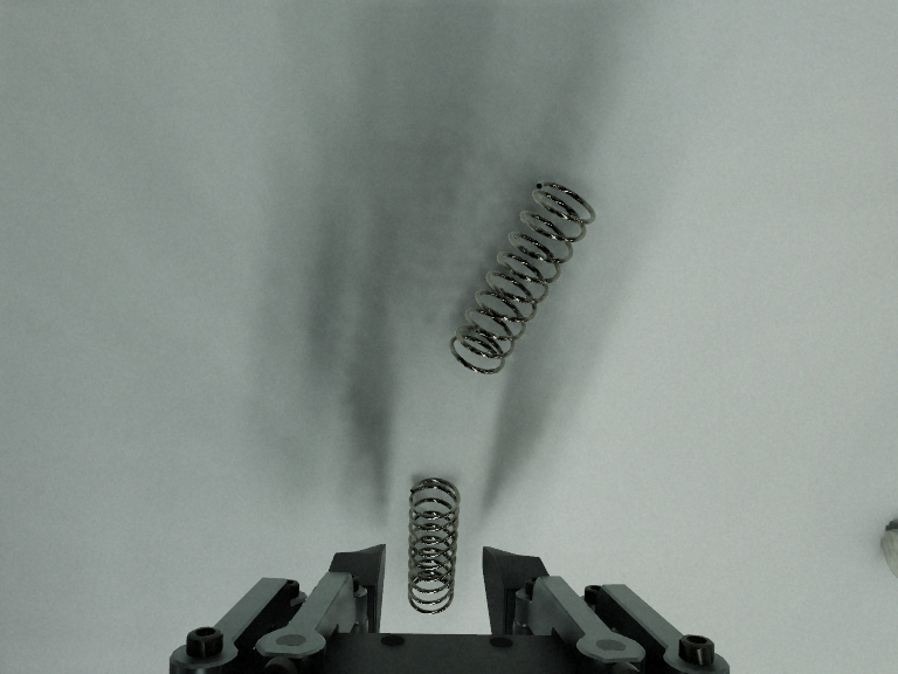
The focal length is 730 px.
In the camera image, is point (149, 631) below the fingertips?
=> Yes
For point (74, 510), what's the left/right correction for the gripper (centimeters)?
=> 11.7 cm to the left
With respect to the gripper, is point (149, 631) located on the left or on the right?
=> Left
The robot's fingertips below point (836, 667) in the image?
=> No
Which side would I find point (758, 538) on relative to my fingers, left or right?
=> Right
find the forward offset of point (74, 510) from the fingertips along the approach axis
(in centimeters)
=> Around 1.3 cm
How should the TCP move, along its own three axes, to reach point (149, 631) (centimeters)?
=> 10.6 cm to the left; 4.2 cm down; 5.1 cm forward
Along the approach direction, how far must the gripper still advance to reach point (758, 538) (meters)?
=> Around 0.017 m
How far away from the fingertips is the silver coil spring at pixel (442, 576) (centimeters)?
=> Around 1.2 cm
